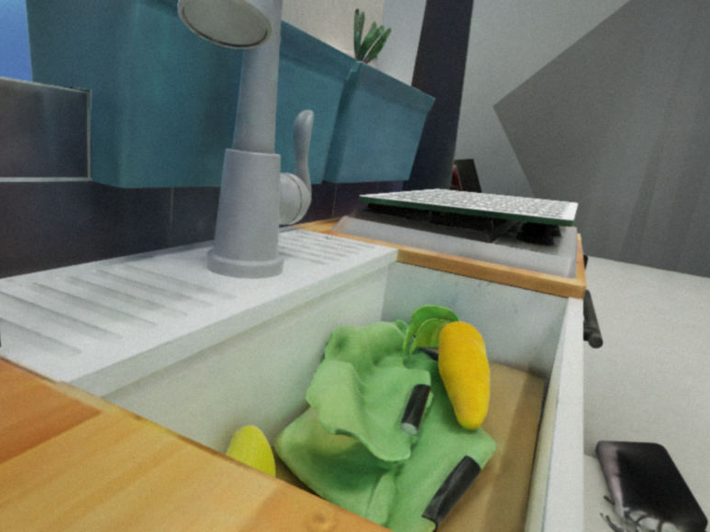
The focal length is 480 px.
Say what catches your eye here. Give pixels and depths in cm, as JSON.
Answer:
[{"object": "checkered marker board", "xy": [560, 214], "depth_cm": 45.3}, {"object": "orange-yellow toy vegetable", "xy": [467, 352], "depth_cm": 33.6}, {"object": "tap lever", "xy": [304, 133], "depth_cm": 33.8}, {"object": "grey faucet", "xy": [258, 31], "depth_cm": 20.1}, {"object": "black case", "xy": [640, 469], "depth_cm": 108.9}]

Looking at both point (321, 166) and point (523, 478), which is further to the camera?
point (321, 166)

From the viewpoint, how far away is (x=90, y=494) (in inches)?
4.33

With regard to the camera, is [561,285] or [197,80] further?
[561,285]

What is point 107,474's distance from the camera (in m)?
0.117

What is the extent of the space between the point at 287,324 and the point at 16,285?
0.465 ft

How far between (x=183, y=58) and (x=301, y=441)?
0.235 meters

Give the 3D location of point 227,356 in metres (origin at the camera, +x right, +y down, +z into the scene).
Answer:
(-0.064, 0.045, 0.243)

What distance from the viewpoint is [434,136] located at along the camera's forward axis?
0.761m

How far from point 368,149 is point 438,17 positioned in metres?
0.327

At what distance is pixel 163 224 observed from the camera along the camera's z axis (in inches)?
13.23

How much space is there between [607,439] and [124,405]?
1.371 meters

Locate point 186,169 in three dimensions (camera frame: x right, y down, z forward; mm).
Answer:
(-106, -60, 301)

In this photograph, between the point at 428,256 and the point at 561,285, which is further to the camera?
the point at 428,256

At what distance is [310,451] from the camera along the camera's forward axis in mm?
284

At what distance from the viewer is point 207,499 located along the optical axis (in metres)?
0.113

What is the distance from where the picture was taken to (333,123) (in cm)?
45.3

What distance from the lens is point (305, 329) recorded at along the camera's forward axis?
1.042 ft
